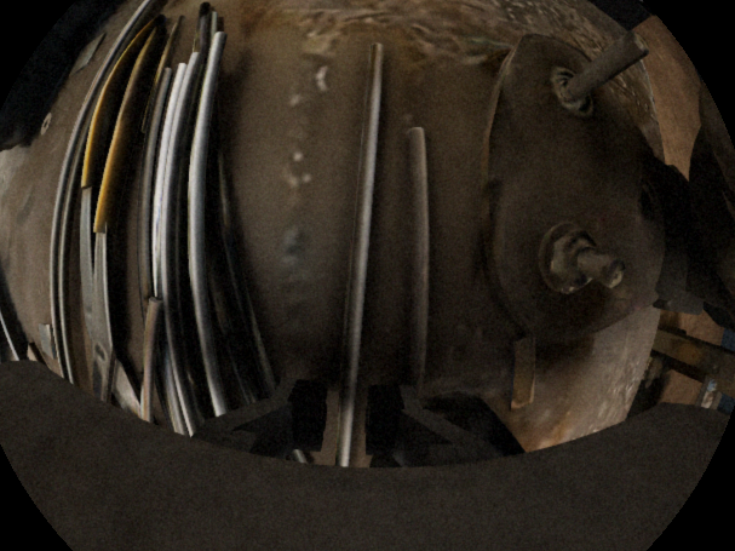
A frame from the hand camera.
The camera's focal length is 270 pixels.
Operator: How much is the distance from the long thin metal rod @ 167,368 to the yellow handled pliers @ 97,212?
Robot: 7.5cm.
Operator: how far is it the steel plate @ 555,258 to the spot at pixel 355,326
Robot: 7.3cm.
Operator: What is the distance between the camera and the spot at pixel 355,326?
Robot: 8.6cm.
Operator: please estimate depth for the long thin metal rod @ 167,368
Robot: 8.4cm.
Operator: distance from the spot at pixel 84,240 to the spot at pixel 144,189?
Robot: 5.0cm.
